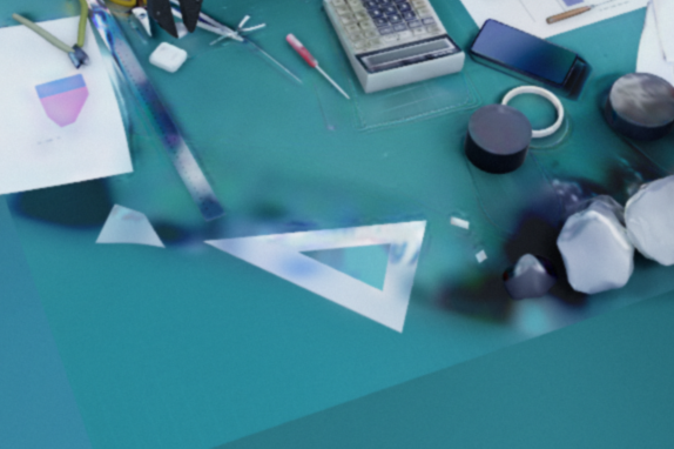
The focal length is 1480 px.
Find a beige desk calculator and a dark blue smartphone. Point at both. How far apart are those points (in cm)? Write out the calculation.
Beige desk calculator: at (390, 21), depth ~ 227.2 cm
Dark blue smartphone: at (519, 59), depth ~ 224.9 cm
Offset across the image ~ 20.4 cm
Depth offset = 227.2 - 224.9 = 2.3 cm
Total distance = sqrt(offset across the image**2 + depth offset**2) = sqrt(20.4**2 + 2.3**2) = 20.5 cm
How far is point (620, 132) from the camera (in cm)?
217.7
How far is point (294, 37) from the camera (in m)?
2.258
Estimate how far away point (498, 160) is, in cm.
210.1
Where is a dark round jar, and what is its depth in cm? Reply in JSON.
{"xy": [622, 124], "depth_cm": 216.2}
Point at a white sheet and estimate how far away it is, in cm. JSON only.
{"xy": [65, 134], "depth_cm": 214.6}
